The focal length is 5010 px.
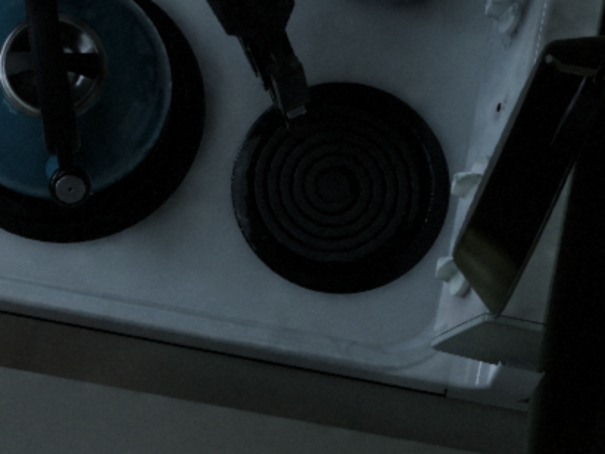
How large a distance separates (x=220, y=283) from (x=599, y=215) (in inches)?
39.13

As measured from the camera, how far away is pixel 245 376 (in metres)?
4.510

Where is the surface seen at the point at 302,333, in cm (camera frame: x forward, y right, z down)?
(440.0, 0.0, 9.4)

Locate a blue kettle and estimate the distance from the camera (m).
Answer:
(68, 155), 4.289 m

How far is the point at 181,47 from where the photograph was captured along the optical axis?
4460 millimetres

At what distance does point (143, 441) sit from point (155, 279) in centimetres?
81.1

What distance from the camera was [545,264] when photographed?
416.0 centimetres

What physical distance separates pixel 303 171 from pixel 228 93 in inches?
4.06

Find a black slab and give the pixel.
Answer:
[527,133]

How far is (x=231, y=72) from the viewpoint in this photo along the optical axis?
14.631 ft

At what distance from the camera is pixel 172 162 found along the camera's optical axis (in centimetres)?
443.3

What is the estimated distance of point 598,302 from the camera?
5302mm

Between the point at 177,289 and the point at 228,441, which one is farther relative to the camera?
the point at 177,289

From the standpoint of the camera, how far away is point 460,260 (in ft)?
11.875

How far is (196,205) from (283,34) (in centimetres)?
20.3

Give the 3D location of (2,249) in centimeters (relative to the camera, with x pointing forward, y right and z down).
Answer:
(441.9, -26.4, 2.0)

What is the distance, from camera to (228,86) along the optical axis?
4457 millimetres
